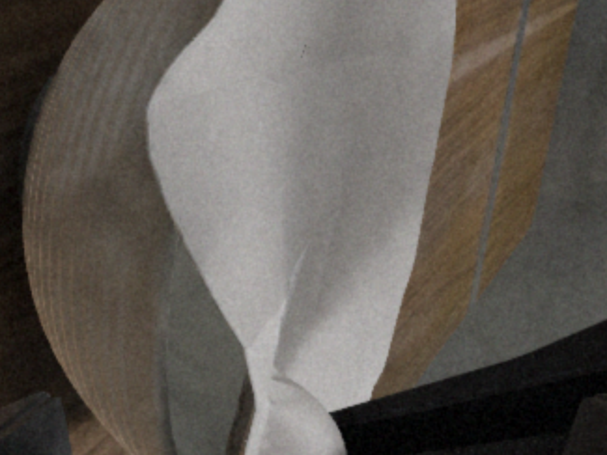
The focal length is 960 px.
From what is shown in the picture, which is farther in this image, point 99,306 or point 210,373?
point 210,373

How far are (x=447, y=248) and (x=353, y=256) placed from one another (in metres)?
0.414

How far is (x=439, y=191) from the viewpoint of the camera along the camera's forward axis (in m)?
0.584

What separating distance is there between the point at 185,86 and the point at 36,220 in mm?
63

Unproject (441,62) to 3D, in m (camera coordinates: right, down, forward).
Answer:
(0.036, -0.043, 0.255)

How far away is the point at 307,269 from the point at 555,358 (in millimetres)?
63

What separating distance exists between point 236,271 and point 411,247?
0.475 ft

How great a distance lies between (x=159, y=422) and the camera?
164mm

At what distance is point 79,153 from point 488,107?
1.687ft

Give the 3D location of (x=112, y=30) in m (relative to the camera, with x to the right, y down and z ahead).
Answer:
(-0.035, -0.036, 0.174)

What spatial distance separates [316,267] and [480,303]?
831 mm

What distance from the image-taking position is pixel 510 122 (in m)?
0.734

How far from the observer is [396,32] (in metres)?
0.225

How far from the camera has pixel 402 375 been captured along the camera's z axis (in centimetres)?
61.1

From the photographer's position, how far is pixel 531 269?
98.1 cm

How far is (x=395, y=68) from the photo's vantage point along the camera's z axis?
0.231 metres

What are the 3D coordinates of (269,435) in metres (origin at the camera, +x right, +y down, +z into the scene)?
(-0.005, 0.029, 0.135)

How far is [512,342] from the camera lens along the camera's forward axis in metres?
1.013

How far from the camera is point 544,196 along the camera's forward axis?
95.3 cm
